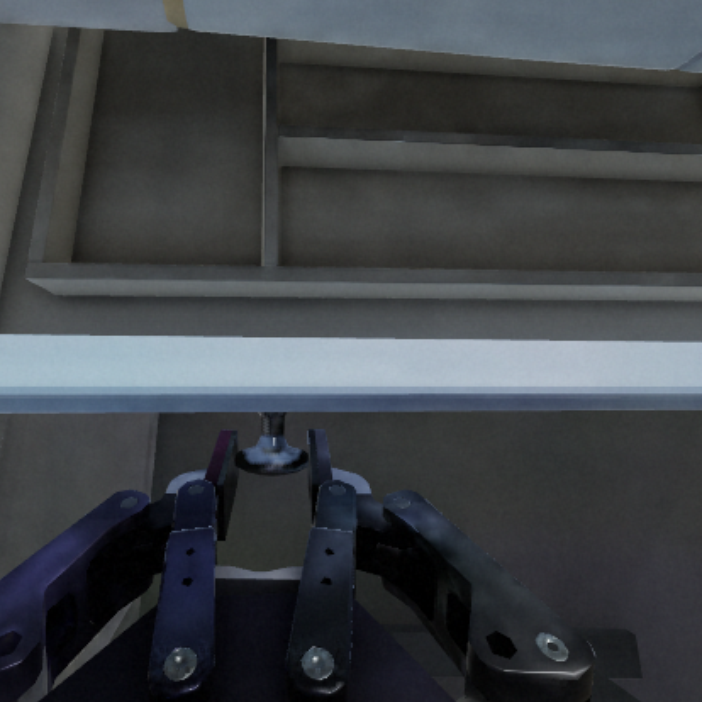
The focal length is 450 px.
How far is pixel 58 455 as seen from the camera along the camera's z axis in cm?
37.7

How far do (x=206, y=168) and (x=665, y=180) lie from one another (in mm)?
293

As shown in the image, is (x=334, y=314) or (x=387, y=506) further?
(x=334, y=314)

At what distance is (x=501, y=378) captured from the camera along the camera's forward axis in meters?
0.13

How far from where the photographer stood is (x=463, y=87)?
279mm

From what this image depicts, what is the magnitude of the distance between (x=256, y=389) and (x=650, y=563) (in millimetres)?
1238

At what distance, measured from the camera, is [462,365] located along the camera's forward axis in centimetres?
12.7

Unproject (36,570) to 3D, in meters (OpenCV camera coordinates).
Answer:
(-0.077, 0.051, 0.109)

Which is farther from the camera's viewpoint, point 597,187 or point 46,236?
point 597,187

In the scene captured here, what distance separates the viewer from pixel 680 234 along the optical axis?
299 millimetres

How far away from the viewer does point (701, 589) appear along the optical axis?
3.714ft

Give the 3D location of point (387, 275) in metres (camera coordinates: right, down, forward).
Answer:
(0.015, -0.041, 0.218)

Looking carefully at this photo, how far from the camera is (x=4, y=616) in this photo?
98mm

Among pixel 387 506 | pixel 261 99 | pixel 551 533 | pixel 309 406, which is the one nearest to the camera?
pixel 309 406

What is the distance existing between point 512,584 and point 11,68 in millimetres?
298

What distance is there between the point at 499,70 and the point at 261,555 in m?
0.90

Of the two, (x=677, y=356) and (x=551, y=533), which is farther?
(x=551, y=533)

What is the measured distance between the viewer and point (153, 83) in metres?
0.23

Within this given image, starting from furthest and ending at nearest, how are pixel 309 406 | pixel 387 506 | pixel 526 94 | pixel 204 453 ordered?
pixel 204 453 > pixel 526 94 > pixel 387 506 > pixel 309 406

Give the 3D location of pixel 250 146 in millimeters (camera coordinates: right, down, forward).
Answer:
(-62, -124, 240)

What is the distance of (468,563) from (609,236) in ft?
0.79

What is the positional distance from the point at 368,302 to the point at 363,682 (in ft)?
0.58

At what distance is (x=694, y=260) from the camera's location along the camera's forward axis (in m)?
0.30
